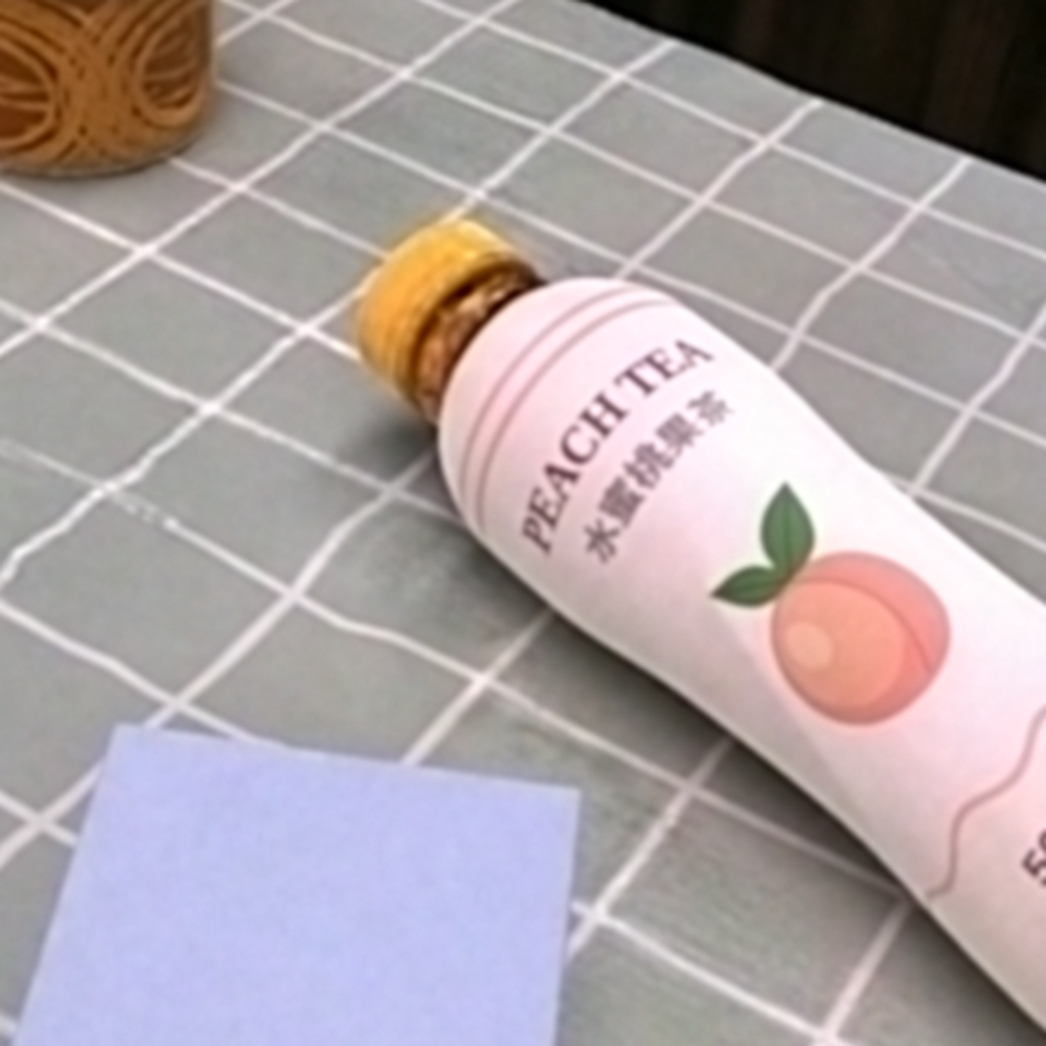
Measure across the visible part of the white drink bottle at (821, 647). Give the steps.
Physical size ≈ 5.4 cm
Edge pixels: (749, 744), (923, 512)
Apparent size = √((923 − 749)² + (744 − 512)²) = 290 px
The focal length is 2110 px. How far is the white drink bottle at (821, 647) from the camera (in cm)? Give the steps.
Distance from the camera = focal length × physical size / apparent size = 2110 × 5.4 / 290 = 39.3 cm
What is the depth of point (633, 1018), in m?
0.372
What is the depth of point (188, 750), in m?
0.308
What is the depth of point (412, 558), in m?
0.449
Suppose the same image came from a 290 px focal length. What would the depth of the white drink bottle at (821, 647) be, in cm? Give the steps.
Distance from the camera = focal length × physical size / apparent size = 290 × 5.4 / 290 = 5.4 cm
